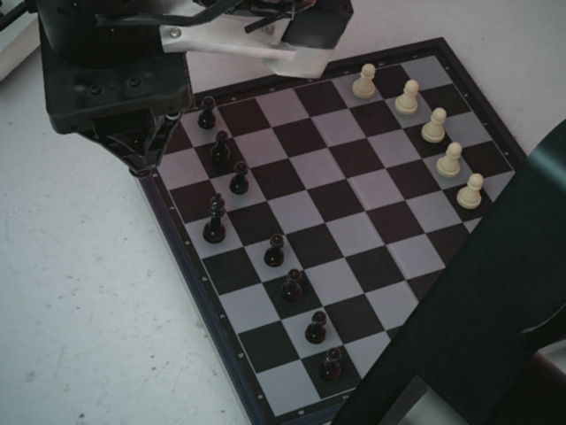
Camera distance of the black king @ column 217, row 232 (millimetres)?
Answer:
About 688 mm
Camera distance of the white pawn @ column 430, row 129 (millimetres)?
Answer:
About 762 mm
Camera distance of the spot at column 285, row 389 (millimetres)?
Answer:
About 640 mm
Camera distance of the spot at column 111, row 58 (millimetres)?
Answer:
About 532 mm
